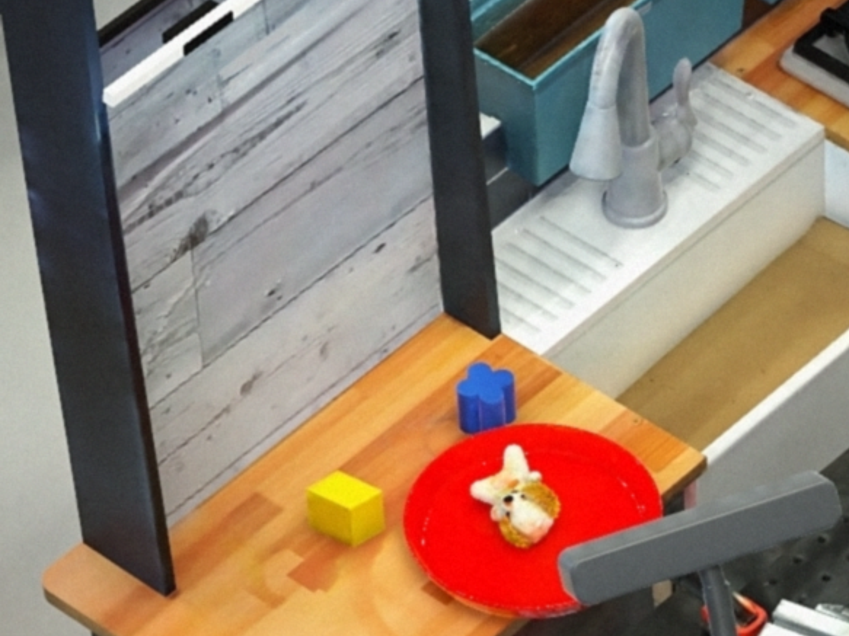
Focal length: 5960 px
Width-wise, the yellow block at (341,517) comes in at 0.06 m.
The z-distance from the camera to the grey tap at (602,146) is 4.28 m.
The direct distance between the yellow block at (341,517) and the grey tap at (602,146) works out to 0.33 m.
